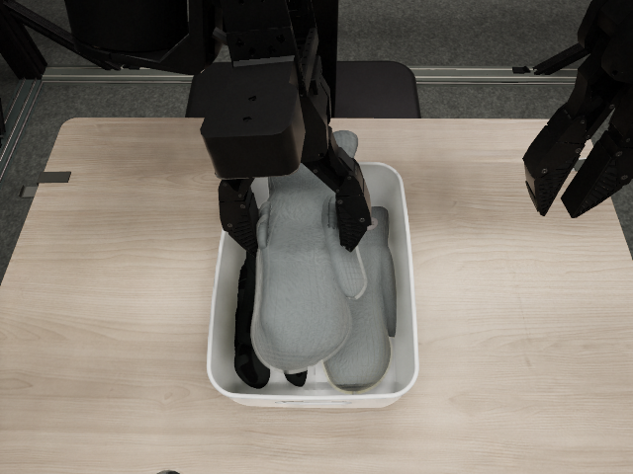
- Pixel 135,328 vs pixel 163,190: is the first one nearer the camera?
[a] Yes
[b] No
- a
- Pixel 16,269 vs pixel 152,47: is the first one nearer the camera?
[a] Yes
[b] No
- b
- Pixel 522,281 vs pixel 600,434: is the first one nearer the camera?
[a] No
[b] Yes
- a
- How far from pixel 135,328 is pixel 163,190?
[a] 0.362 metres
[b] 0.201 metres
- b
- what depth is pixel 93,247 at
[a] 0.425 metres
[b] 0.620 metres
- b
